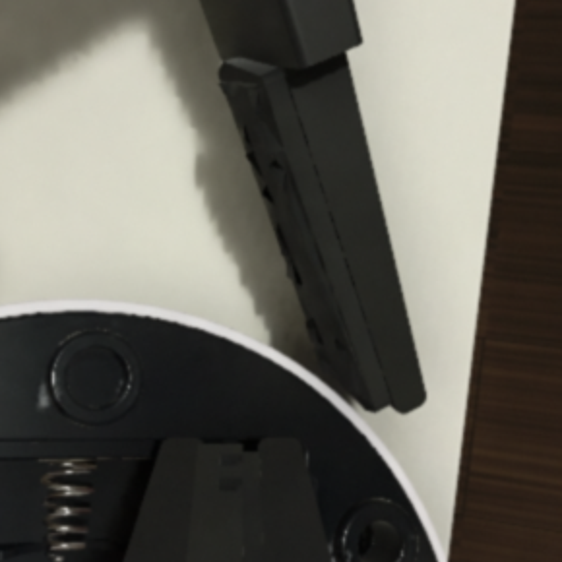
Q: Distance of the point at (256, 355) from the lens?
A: I'd estimate 3.6 inches.
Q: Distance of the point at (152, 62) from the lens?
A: I'd estimate 4.8 inches.
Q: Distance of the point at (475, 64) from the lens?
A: I'd estimate 4.4 inches.
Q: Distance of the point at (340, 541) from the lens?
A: I'd estimate 3.6 inches.
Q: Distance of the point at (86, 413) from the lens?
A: I'd estimate 3.3 inches.
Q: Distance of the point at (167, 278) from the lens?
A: I'd estimate 4.9 inches.
